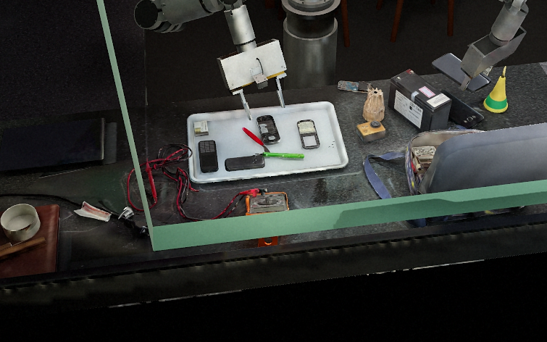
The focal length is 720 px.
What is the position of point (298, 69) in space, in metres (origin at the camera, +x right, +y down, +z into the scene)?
(0.073, -0.302, 2.123)

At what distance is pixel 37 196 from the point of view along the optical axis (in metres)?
1.696

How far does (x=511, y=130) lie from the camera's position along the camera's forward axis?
55.19 inches

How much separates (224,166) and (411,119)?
0.490 m

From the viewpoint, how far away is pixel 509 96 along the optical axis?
1907 millimetres

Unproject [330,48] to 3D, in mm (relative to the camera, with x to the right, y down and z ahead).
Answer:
(165, -358, 2085)

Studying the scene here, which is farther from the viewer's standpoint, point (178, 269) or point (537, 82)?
point (537, 82)

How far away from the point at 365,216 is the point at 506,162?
0.336m

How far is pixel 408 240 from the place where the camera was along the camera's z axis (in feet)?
4.851

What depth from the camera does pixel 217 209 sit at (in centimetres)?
165.8

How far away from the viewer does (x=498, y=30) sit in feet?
5.191

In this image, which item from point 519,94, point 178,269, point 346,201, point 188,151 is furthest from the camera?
point 519,94

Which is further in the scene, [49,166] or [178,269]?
[49,166]

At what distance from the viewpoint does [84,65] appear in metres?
2.042

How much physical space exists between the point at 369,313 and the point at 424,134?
1.438ft

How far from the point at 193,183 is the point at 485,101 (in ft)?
2.600

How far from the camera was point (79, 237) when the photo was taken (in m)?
1.609

